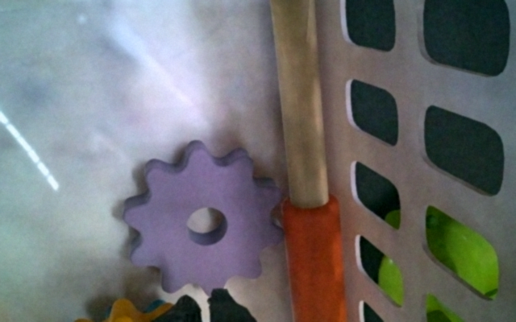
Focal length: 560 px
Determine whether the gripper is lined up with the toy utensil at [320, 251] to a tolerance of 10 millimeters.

no

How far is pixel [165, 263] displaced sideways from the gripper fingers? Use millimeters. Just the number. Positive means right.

-15

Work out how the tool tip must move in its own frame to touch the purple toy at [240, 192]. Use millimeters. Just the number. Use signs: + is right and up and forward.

9, 17, 32

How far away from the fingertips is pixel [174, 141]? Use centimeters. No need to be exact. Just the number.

5

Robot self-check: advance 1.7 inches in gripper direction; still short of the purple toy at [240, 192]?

no

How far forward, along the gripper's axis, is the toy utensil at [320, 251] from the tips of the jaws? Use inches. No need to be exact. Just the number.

1

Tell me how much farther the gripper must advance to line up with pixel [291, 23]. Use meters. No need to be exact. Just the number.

0.04

